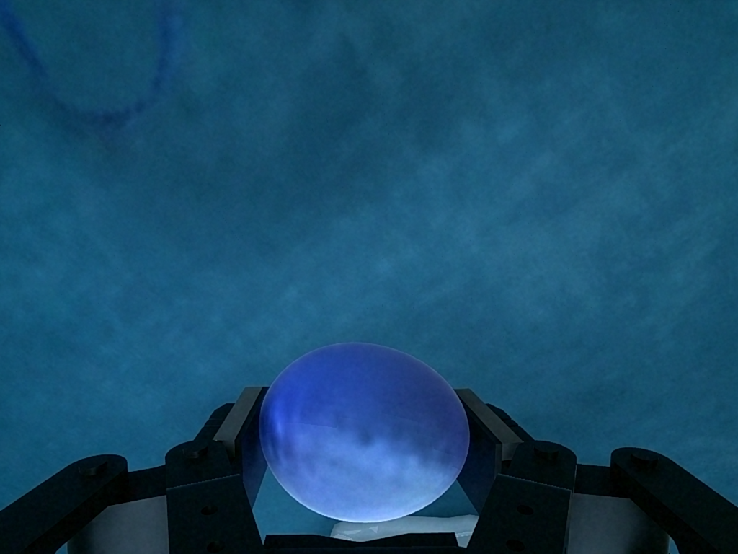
<question>distance camera the spot at (482, 404)
Tell me briefly.</question>
<answer>Close to 13 cm.</answer>
<question>Report the depth value at the spot at (158, 496). Tell me briefly.</question>
<answer>It's about 10 cm away.</answer>
<question>Depth check: which is nearer the camera, the spot at (179, 544) or the spot at (612, 538)? Tell me briefly.</question>
<answer>The spot at (179, 544), by the look of it.</answer>
